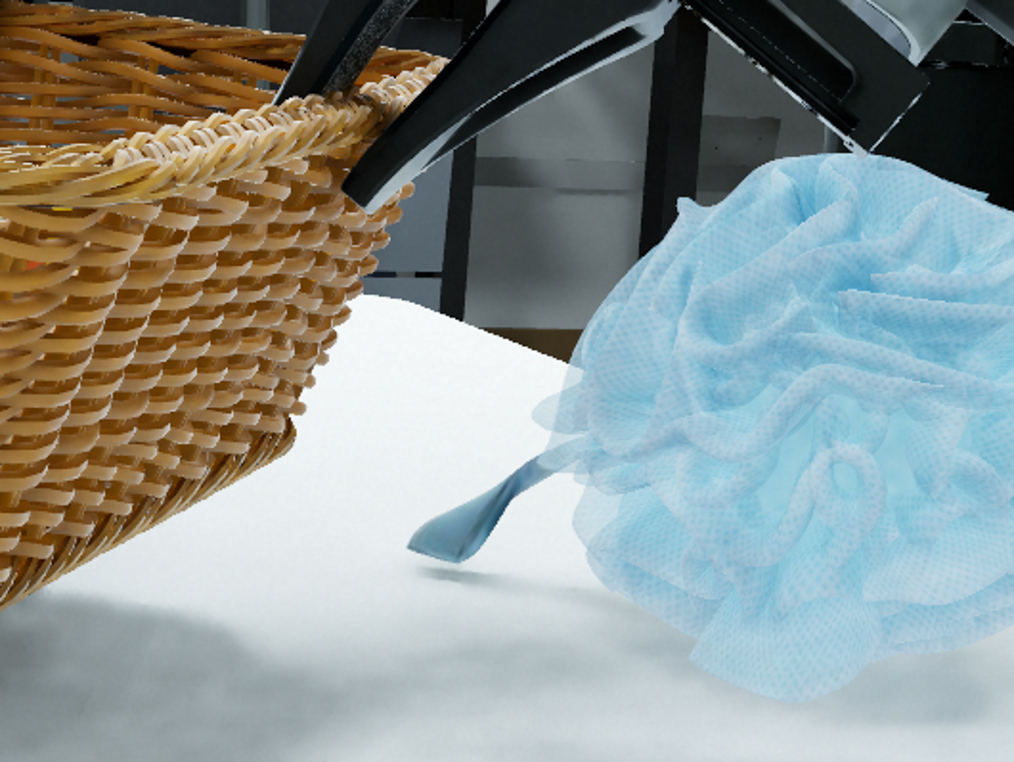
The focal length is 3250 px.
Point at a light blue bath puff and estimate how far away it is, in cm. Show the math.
Position in the image: (737, 389)
Endpoints: (694, 666), (904, 161)
Size in the image = √((904 - 694)² + (666 - 161)²) = 547 px
Physical size ≈ 12.4 cm
Distance from the camera = focal length · physical size / size in the image = 3250 · 12.4 / 547 = 73.7 cm
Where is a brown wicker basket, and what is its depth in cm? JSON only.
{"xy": [182, 295], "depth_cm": 60.1}
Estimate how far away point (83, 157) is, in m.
0.52
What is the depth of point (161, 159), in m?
0.54
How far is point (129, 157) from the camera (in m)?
0.53
